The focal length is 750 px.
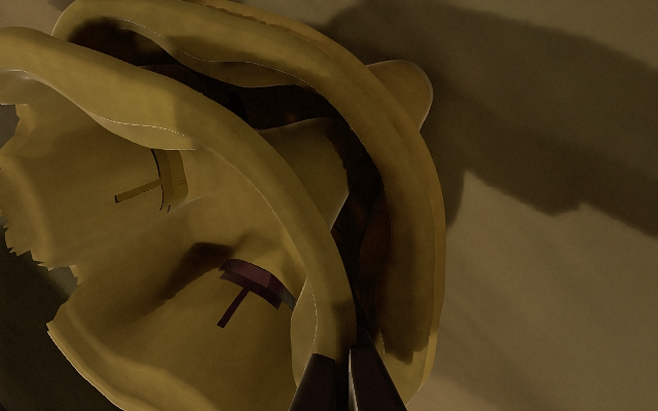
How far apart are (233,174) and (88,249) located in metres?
0.04

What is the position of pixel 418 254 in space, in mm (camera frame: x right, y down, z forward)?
(17, 9, 140)

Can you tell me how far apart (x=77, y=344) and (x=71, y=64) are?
9.8cm

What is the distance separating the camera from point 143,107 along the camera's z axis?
0.12 m

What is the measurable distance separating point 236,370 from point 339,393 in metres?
0.06

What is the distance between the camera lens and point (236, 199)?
19.7cm

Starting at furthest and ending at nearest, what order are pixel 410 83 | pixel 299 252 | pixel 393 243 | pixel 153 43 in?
pixel 153 43, pixel 410 83, pixel 393 243, pixel 299 252

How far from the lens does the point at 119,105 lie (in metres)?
0.13

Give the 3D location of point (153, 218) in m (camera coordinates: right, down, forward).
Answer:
(-0.047, 0.003, 0.202)

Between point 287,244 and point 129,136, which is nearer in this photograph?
point 129,136

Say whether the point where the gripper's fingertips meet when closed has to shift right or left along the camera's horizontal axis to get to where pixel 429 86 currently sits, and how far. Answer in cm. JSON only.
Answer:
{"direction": "right", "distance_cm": 2.1}

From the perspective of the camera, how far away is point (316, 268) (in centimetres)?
12.0

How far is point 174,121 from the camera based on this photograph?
0.12 meters

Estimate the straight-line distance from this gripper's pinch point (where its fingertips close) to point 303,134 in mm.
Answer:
44

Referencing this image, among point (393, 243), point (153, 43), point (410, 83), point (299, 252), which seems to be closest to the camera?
point (299, 252)

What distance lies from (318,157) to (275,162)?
0.03 m

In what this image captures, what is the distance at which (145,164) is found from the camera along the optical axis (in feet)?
0.62

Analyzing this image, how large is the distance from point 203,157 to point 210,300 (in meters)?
0.04

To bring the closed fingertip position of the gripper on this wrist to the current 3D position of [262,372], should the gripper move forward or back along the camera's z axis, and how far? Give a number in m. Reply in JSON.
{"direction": "forward", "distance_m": 0.043}

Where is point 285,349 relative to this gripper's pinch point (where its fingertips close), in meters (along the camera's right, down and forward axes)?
(-0.013, 0.008, 0.047)

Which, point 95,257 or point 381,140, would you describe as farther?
point 95,257

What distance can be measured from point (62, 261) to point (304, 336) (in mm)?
82

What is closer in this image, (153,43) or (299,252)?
(299,252)

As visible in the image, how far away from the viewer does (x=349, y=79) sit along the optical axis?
13.1cm

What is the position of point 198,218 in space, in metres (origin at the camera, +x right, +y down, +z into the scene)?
(-0.037, 0.004, 0.211)

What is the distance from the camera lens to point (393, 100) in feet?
0.44

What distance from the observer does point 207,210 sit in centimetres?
20.7
